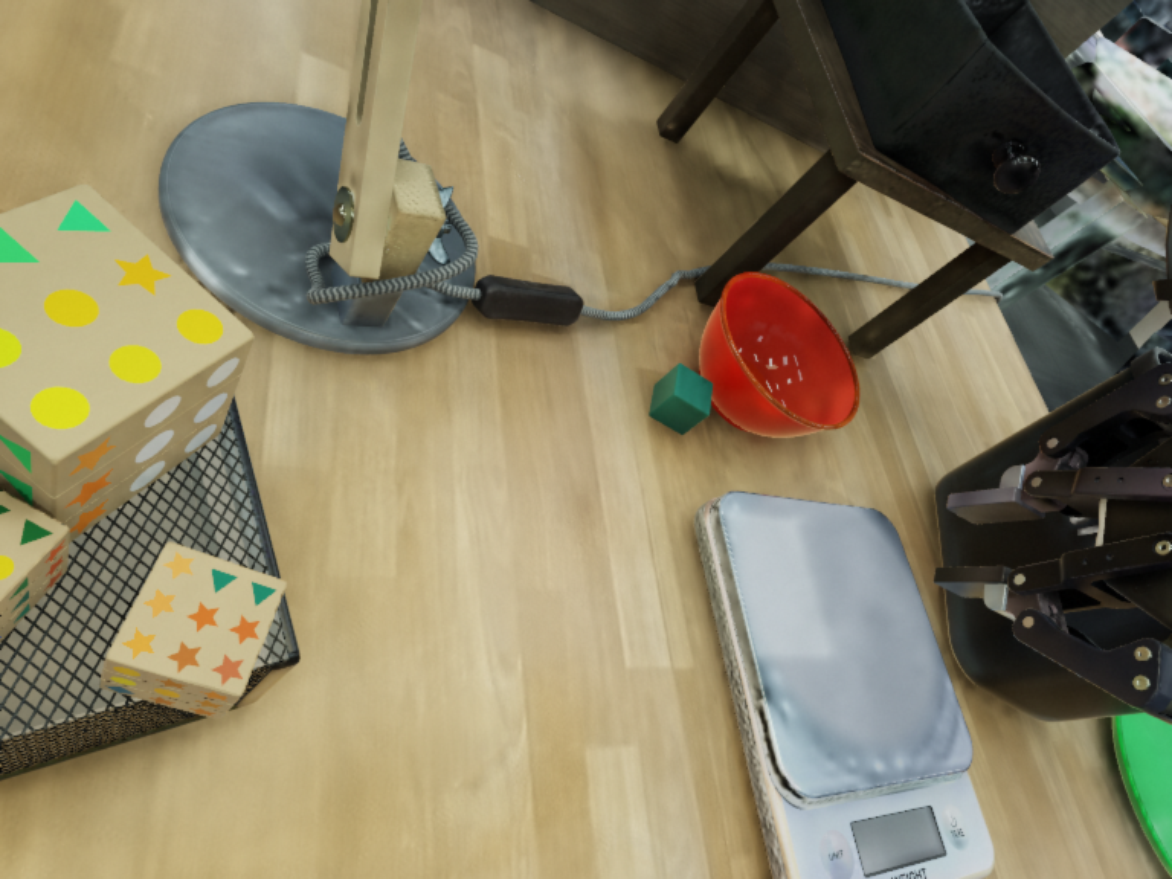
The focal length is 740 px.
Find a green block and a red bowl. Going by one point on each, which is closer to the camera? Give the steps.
Green block: pixel (693, 391), depth ≈ 41.7 cm
Red bowl: pixel (750, 336), depth ≈ 49.7 cm
Comparison: 41.7 < 49.7
Closer: green block
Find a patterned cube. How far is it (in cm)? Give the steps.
Pixel: (220, 627)
Opposite edges: (162, 704), (221, 558)
Size in pixels = √((221 − 162)² + (704 − 558)²) = 157 px
Physical size ≈ 3.9 cm
Depth = focal length × physical size / size in pixels = 740 × 3.9 / 157 = 18.4 cm
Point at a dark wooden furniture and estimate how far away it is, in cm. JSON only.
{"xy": [695, 96], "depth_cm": 55.5}
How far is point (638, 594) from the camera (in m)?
0.363
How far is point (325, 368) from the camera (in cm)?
32.9
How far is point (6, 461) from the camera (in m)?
0.163
